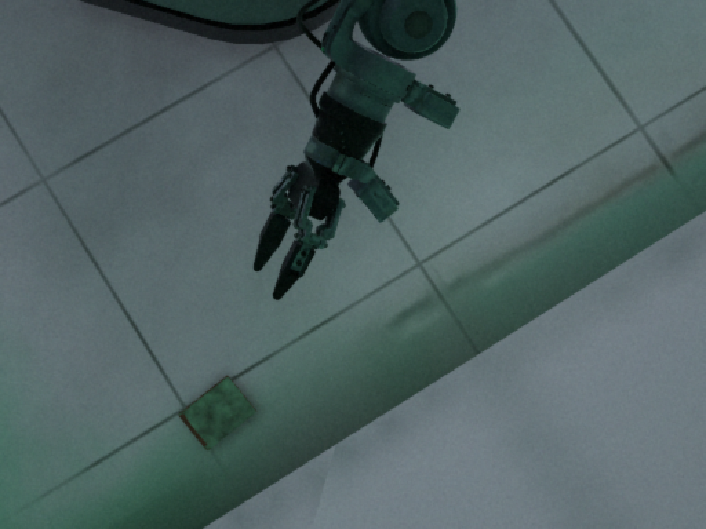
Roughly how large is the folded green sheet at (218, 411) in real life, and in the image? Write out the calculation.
True span ≈ 6.7 cm
Edges: (192, 432), (242, 392)
Span in the image = √((242 - 192)² + (432 - 392)²) = 64 px
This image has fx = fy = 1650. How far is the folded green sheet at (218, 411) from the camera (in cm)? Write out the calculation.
Depth = focal length · true span / span in the image = 1650 · 6.7 / 64 = 172.7 cm
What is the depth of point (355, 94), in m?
1.549
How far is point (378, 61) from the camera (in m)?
1.536
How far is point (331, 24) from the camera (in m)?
1.550
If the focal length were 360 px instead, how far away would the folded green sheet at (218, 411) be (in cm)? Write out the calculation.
Depth = focal length · true span / span in the image = 360 · 6.7 / 64 = 37.7 cm
